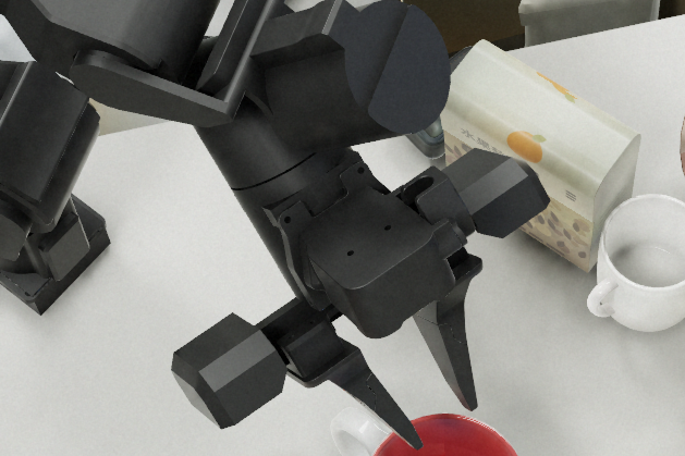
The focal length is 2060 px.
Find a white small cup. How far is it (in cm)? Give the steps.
Pixel: (669, 245)
Endpoints: (637, 330), (665, 194)
Apparent size = √((665 - 637)² + (330 - 194)²) = 139 px
True size ≈ 7.9 cm
Depth = focal length · true size / apparent size = 2060 · 7.9 / 139 = 117.1 cm
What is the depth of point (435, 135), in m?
1.191
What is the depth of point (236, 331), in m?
0.936
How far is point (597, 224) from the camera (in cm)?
112.3
